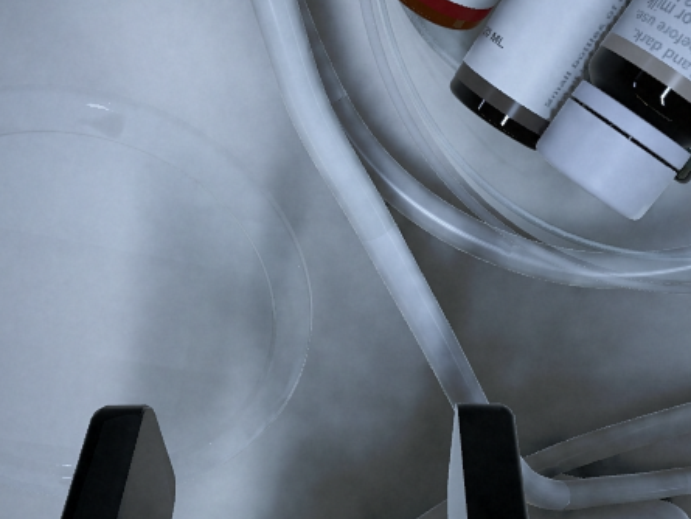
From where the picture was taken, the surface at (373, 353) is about 22.2 centimeters away.
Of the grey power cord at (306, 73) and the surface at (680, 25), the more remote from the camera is the grey power cord at (306, 73).
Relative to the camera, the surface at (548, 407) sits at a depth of 23.5 centimeters.
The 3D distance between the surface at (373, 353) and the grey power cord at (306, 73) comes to 9.8 centimeters.
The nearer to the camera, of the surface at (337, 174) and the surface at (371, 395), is the surface at (337, 174).
